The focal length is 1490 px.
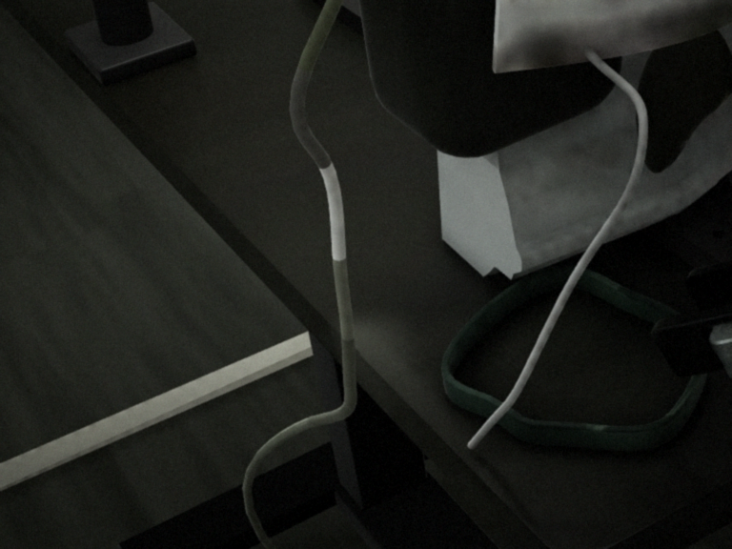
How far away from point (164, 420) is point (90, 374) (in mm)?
170

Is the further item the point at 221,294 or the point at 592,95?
the point at 221,294

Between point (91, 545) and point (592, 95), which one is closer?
point (592, 95)

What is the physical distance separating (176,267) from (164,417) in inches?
15.05

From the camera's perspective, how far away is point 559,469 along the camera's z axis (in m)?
0.556

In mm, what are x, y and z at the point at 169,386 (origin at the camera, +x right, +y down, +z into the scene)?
(-273, 155, 2069)

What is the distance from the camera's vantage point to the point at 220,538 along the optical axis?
64.66 inches

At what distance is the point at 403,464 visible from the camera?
1643 mm

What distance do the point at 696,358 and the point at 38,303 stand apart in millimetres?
1868

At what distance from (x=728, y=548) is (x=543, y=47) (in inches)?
51.94

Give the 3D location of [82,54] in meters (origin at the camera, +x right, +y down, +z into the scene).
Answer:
(-0.167, -0.129, 0.878)

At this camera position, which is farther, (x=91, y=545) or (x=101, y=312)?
(x=101, y=312)

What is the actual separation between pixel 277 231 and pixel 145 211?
177.4cm

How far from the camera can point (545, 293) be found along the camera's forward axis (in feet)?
2.114

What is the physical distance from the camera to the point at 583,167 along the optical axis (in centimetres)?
61.7

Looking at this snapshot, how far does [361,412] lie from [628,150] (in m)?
0.977

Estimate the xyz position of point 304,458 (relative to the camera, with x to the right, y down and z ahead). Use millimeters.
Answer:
(-71, 214, 1727)

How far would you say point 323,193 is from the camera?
735mm

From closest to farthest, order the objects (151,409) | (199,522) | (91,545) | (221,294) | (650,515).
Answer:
1. (650,515)
2. (199,522)
3. (91,545)
4. (151,409)
5. (221,294)

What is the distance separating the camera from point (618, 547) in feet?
1.716

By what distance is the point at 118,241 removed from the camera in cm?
239.0

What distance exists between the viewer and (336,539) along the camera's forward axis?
5.857 ft

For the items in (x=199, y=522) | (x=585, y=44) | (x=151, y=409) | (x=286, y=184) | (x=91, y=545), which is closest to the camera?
(x=585, y=44)
